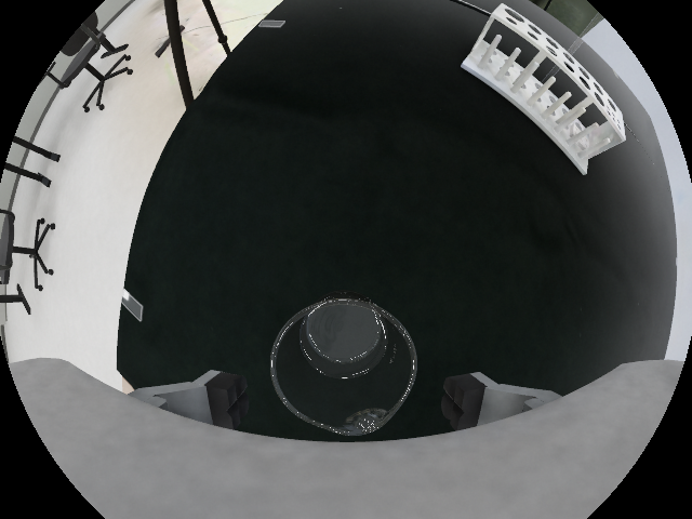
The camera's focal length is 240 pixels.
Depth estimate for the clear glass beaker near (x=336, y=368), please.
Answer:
162 mm
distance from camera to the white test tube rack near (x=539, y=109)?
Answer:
209 mm
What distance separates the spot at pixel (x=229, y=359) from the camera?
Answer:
197 mm
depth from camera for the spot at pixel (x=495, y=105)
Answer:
217 mm
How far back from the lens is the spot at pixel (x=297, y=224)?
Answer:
205 mm
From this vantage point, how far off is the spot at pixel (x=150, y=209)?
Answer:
205 mm
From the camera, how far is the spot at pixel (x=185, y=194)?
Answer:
206 mm
